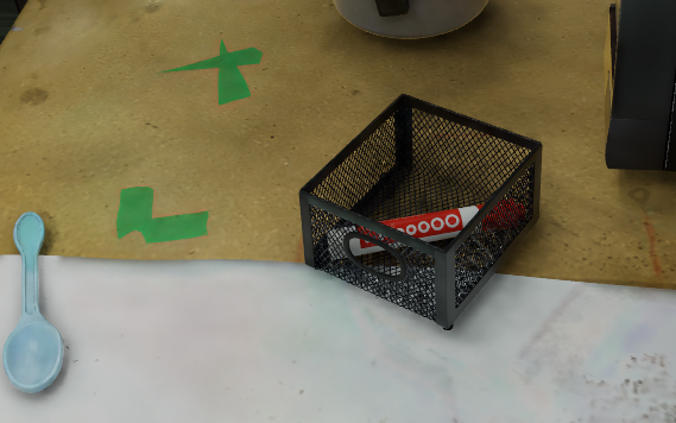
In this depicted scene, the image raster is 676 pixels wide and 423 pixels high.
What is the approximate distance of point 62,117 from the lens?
853 mm

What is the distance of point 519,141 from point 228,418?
234 mm

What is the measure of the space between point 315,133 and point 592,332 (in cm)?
24.7

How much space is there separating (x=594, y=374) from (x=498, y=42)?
308mm

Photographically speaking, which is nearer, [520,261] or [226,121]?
[520,261]

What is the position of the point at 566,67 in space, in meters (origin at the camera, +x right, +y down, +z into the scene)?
(0.162, -0.102, 0.848)

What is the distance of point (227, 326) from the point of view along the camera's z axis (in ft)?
2.293

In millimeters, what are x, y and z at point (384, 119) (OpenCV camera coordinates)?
(28, -56, 735)

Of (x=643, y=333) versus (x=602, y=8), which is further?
(x=602, y=8)

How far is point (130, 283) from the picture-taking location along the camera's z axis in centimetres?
72.5

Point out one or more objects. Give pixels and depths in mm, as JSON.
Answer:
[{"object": "black mesh basket", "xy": [317, 257], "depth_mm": 725}]

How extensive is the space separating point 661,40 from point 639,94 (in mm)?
39

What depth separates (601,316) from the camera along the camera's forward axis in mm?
680

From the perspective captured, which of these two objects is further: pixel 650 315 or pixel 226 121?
pixel 226 121

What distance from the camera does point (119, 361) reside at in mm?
687

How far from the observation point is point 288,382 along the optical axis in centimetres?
66.7

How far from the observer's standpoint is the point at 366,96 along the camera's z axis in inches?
33.17

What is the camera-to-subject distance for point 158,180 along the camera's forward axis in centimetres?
79.8
